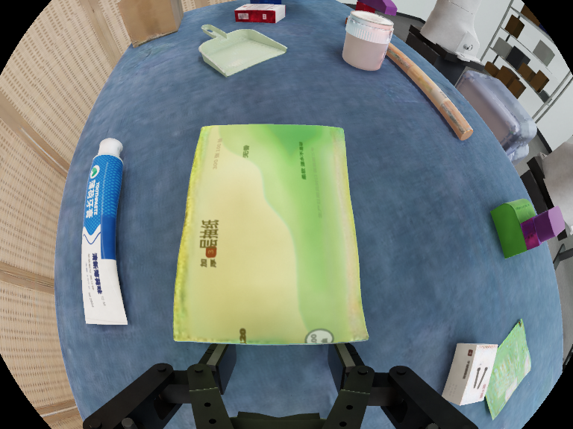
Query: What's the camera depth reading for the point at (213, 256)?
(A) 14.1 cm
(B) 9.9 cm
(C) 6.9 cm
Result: (B) 9.9 cm
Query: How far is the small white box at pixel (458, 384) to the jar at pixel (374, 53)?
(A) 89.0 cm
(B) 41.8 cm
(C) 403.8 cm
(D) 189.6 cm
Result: (B) 41.8 cm
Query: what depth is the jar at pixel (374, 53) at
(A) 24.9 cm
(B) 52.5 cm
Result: (A) 24.9 cm
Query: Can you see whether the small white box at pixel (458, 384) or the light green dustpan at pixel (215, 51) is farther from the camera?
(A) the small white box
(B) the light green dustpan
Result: (B) the light green dustpan
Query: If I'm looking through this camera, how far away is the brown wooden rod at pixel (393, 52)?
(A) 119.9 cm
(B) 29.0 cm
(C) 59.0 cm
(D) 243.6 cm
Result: (B) 29.0 cm
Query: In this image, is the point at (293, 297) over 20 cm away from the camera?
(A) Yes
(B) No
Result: (B) No
